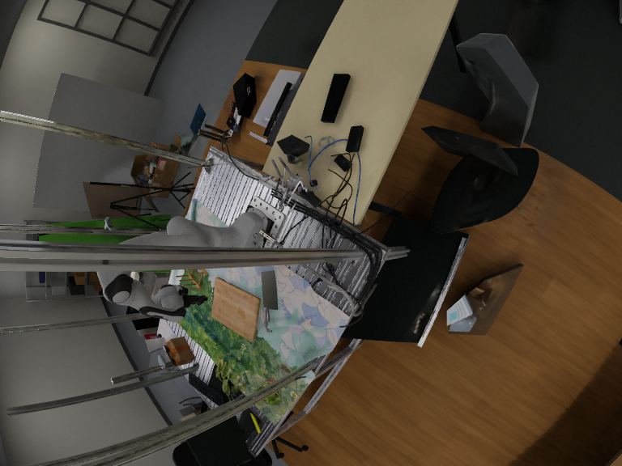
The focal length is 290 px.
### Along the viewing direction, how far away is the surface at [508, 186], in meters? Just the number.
1.00

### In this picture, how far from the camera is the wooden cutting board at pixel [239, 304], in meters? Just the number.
1.38

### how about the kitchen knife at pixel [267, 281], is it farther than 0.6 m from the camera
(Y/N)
Y

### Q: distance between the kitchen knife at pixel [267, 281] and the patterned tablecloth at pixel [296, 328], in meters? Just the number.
0.25

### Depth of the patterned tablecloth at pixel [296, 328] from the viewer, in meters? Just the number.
1.21

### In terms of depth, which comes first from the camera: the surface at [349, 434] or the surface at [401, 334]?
surface at [401, 334]

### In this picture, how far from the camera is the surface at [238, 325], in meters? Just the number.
1.39

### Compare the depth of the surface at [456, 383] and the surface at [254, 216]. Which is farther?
surface at [456, 383]

